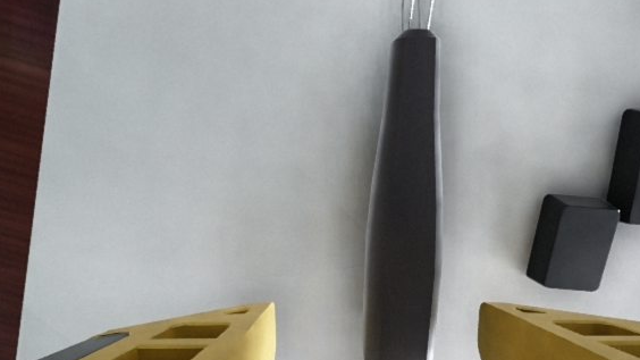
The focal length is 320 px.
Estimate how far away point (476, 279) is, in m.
0.099
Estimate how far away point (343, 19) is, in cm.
8.4
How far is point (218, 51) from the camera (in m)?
0.086
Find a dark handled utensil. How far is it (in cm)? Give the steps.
Pixel: (398, 157)
Endpoints: (373, 173), (441, 175)
Span in pixels = √((441 - 373)² + (175 - 173)²) = 68 px
Physical span ≈ 1.6 cm
Distance = focal length · physical span / span in pixels = 320 · 1.6 / 68 = 7.5 cm
